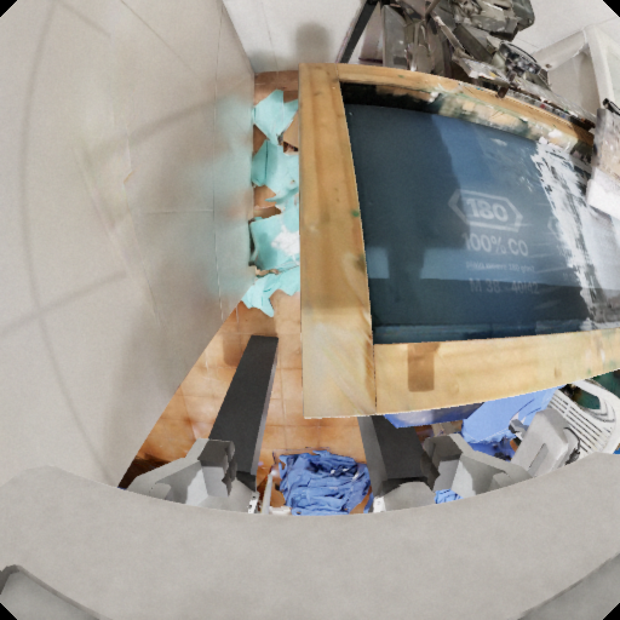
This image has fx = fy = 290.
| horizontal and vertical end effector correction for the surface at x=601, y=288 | 278mm right, then 69mm up. |
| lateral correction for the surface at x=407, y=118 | Right. |
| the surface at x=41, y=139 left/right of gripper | Left. |
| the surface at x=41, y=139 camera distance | 160mm. |
